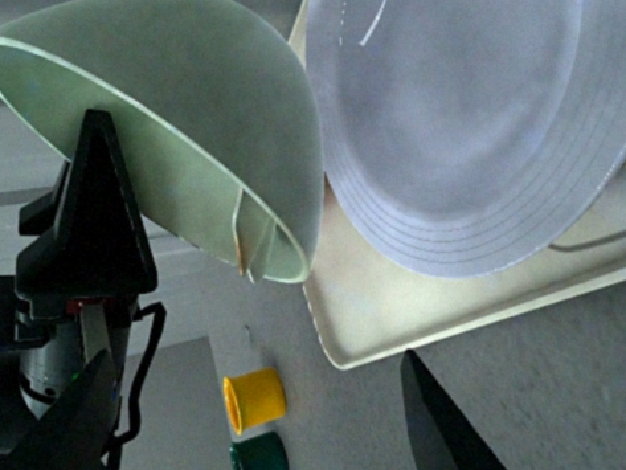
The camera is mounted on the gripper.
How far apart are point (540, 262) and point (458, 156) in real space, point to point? About 2.7 inches
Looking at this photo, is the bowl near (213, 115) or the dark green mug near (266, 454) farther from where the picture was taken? The dark green mug
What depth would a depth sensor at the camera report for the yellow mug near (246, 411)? About 23.2 inches
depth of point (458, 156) About 9.5 inches
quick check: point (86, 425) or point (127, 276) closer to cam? Point (86, 425)
